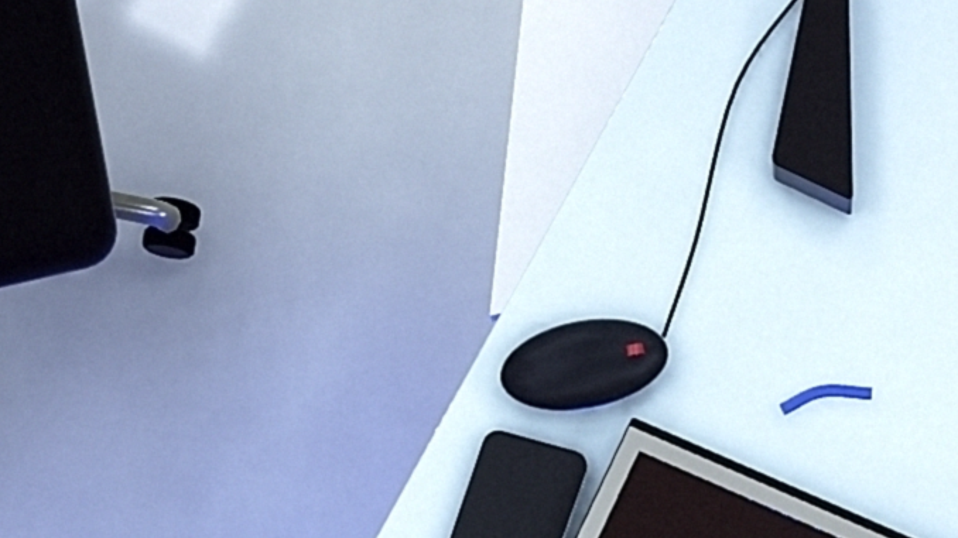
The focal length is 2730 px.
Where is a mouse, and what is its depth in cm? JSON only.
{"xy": [546, 367], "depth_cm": 202.2}
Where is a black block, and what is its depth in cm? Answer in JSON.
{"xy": [820, 113], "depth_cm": 203.5}
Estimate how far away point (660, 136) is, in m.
2.085
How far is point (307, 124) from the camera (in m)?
2.846
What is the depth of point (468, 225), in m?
2.814
